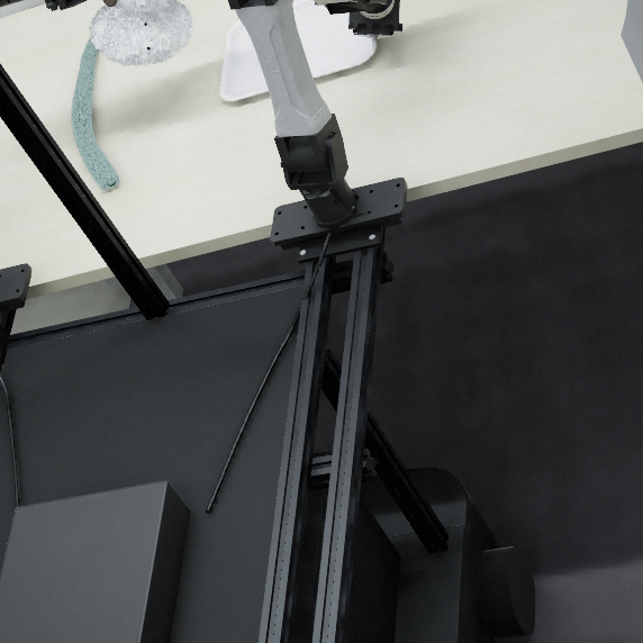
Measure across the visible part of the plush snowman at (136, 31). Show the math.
True size ~ 15.6 cm
Edges: (89, 31), (190, 31)
Size in the image = 190 - 89 = 101 px
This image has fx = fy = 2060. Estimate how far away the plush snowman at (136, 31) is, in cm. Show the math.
Depth = focal length * true size / size in the image = 2060 * 15.6 / 101 = 318.2 cm
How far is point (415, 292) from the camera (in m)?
3.845
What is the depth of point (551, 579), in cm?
329.8
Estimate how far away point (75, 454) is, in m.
2.866
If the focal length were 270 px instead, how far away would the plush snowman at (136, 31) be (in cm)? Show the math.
Depth = focal length * true size / size in the image = 270 * 15.6 / 101 = 41.7 cm
